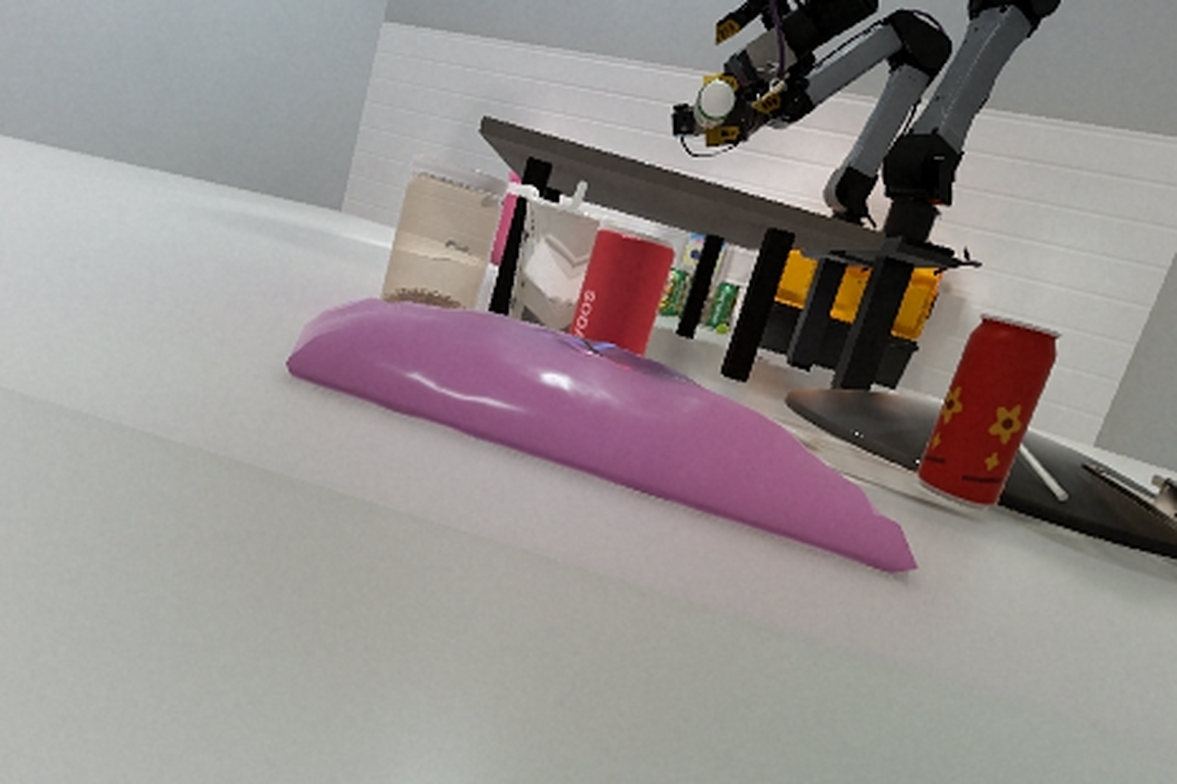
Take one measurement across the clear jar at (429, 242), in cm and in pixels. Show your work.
Physical size ≈ 8.7 cm
Endpoints: (395, 234), (491, 258)
Size in pixels = √((491 - 395)² + (258 - 234)²) = 99 px
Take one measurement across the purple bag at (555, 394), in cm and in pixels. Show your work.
Physical size ≈ 32.7 cm
Endpoints: (314, 316), (867, 497)
Size in pixels = √((867 - 314)² + (497 - 316)²) = 582 px
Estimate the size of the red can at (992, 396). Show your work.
Physical size ≈ 14.0 cm
Endpoints: (951, 500), (1022, 322)
Size in pixels = √((1022 - 951)² + (500 - 322)²) = 192 px
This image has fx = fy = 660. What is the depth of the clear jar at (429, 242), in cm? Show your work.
Distance from the camera = focal length × physical size / size in pixels = 660 × 8.7 / 99 = 58.0 cm
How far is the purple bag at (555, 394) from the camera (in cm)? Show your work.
Distance from the camera = focal length × physical size / size in pixels = 660 × 32.7 / 582 = 37.1 cm
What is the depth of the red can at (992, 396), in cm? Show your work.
Distance from the camera = focal length × physical size / size in pixels = 660 × 14.0 / 192 = 48.1 cm
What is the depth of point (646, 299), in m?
0.531
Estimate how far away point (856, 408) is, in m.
0.676
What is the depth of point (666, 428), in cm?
34.9
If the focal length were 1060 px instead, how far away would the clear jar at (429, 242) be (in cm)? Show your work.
Distance from the camera = focal length × physical size / size in pixels = 1060 × 8.7 / 99 = 93.2 cm
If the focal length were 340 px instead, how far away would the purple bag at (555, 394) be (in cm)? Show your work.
Distance from the camera = focal length × physical size / size in pixels = 340 × 32.7 / 582 = 19.1 cm
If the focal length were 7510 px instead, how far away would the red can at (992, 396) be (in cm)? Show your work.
Distance from the camera = focal length × physical size / size in pixels = 7510 × 14.0 / 192 = 547.6 cm
